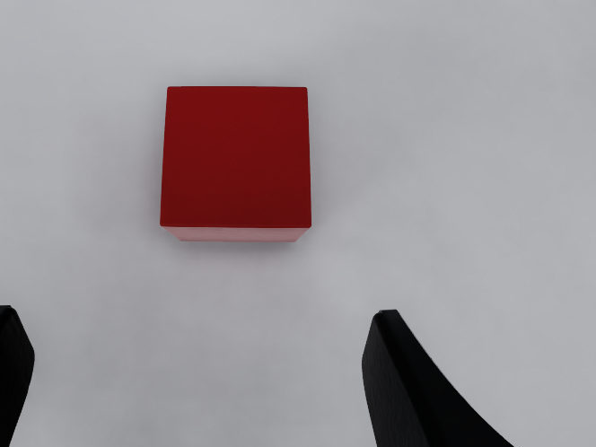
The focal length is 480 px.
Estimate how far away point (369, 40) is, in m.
0.214
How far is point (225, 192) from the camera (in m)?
0.148
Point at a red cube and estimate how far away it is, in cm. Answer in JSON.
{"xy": [256, 154], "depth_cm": 15.1}
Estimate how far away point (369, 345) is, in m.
0.110
